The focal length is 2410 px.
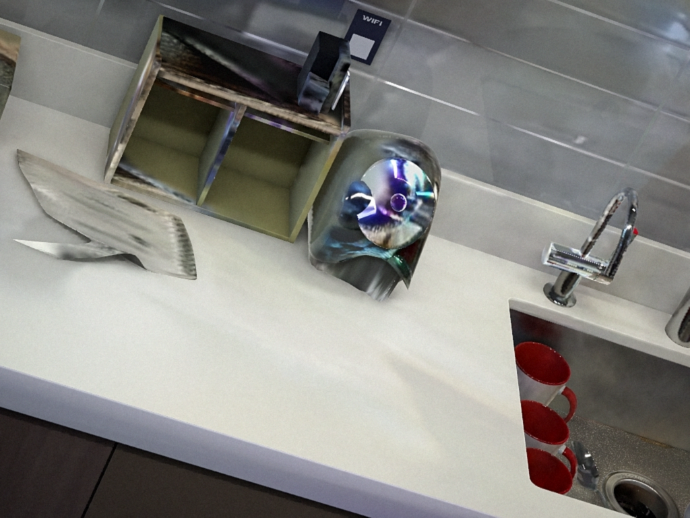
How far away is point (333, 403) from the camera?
10.062 feet

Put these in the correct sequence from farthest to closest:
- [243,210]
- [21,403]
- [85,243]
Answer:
1. [243,210]
2. [85,243]
3. [21,403]

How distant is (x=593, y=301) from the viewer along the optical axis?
11.526ft

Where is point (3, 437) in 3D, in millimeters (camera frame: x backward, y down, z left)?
(-2941, 217, 417)

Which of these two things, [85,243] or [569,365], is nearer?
[85,243]

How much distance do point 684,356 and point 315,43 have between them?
739mm

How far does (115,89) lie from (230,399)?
0.560 meters

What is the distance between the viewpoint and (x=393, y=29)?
3299mm

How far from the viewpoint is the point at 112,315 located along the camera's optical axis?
302.9 centimetres

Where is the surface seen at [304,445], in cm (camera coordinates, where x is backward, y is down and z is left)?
(-297.5, 23.0, 5.0)

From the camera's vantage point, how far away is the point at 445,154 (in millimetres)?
3417

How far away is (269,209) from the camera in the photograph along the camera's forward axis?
10.996 feet

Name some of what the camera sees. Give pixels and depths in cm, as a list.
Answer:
- rack [223,137]: 324.6 cm
- black box [319,75]: 320.7 cm
- gray sheet [172,248]: 319.1 cm
- small chrome tap [580,265]: 343.6 cm

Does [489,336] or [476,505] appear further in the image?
[489,336]

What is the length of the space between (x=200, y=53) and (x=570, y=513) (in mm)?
779

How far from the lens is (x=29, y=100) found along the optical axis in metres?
3.339

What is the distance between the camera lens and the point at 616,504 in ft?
11.329

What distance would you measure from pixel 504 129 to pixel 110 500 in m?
0.809
